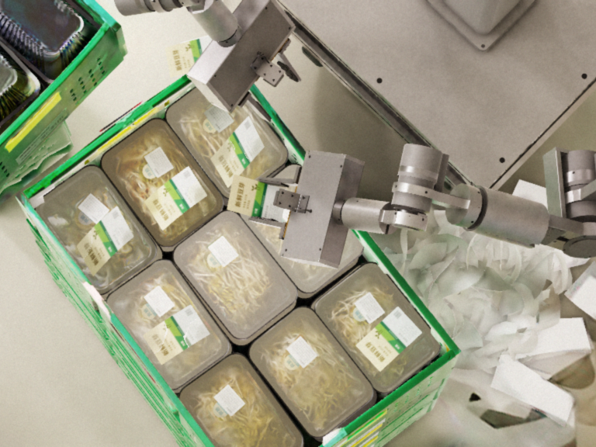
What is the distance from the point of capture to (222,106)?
4281mm

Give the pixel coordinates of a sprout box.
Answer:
(143,154)

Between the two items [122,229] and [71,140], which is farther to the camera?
[71,140]

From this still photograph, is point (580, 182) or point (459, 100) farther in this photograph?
point (459, 100)

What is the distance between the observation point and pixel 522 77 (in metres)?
4.905

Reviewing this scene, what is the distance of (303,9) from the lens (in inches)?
193.74

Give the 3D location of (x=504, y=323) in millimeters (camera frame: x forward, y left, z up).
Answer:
(5170, -366, -178)

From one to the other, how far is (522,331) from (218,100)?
1153 millimetres

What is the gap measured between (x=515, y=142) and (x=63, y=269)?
0.799m

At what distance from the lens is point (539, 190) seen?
5.270 m

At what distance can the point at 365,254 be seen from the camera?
15.070 feet

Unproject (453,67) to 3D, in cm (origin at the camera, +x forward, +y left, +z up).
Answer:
(490.7, -26.1, 26.3)

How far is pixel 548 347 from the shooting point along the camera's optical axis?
5.212 metres

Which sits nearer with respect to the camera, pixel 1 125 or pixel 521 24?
pixel 1 125

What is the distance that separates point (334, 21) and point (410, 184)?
78.9 centimetres

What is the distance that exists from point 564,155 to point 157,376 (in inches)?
27.59

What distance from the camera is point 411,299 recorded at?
444.4cm

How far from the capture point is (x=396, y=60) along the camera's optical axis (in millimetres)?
4907
